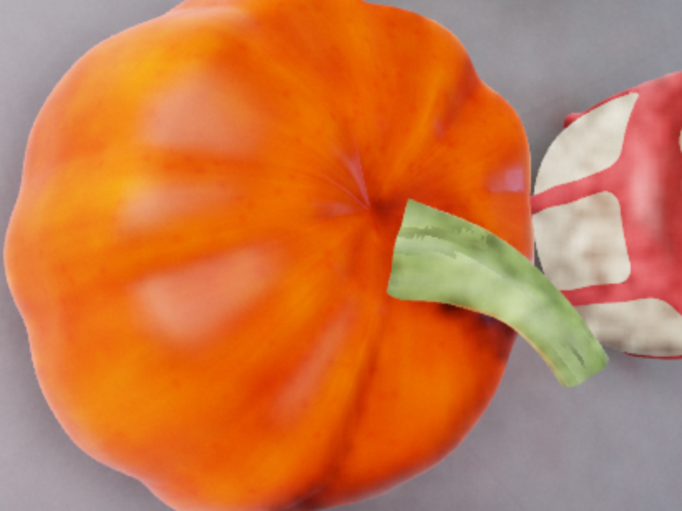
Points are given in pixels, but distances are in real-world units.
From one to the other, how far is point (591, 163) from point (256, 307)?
0.108 m

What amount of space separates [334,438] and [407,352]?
0.013 meters

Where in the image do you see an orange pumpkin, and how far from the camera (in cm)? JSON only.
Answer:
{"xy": [307, 233], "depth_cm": 9.1}

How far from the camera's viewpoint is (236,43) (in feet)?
0.308

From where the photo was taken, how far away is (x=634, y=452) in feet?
0.623

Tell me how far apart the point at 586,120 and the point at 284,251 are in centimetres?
11.8

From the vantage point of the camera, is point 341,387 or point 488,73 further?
point 488,73

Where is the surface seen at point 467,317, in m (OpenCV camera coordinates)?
(0.016, 0.008, 0.100)

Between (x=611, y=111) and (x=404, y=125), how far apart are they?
9.2 centimetres

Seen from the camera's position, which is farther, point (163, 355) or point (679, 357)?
point (679, 357)

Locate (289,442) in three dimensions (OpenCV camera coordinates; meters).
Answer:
(-0.006, 0.021, 0.090)

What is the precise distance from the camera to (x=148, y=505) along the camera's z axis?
0.134 meters

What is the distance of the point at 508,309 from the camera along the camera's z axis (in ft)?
0.289

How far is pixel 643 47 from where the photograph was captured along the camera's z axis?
218mm

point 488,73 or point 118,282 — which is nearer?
point 118,282

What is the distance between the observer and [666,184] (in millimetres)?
157

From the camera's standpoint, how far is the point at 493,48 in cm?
19.0

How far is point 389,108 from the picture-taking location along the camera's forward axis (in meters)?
0.102
